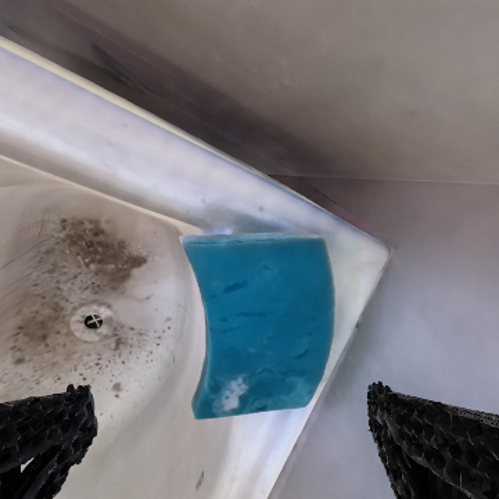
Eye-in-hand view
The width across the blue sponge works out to 7.3 centimeters.
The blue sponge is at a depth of 14.5 centimeters.
